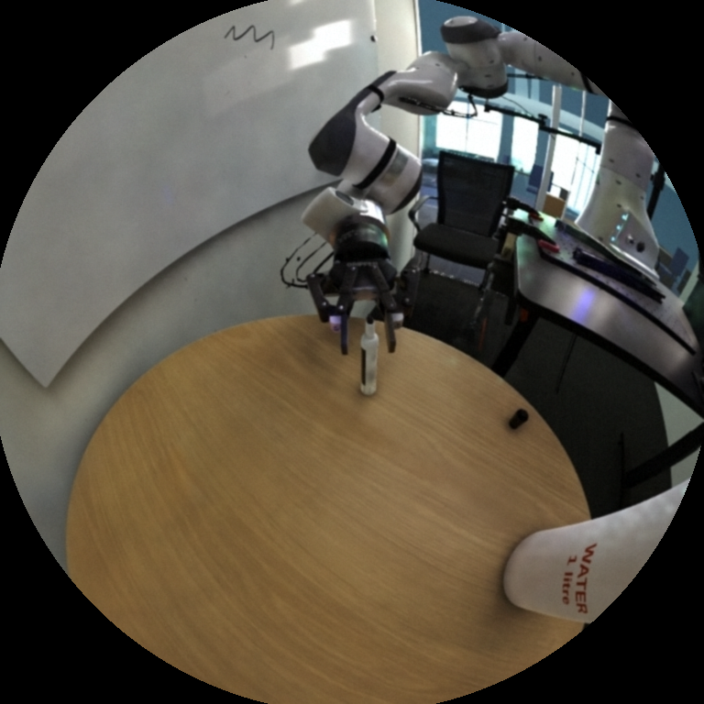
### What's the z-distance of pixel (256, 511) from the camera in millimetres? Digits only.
210

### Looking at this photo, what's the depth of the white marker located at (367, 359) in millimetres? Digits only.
250

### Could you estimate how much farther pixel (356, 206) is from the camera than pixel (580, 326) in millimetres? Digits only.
92

